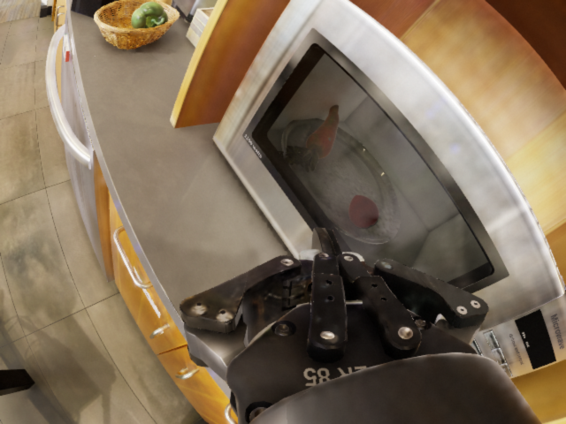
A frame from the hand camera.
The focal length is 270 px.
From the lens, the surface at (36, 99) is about 103.4cm away.
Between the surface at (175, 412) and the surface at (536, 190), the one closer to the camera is the surface at (536, 190).
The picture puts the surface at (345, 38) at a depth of 20.5cm.
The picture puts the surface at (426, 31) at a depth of 46.2cm.
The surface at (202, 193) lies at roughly 34.1cm from the camera.
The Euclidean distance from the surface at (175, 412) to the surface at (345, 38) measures 118.4cm.
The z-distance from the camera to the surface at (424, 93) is 18.0cm.
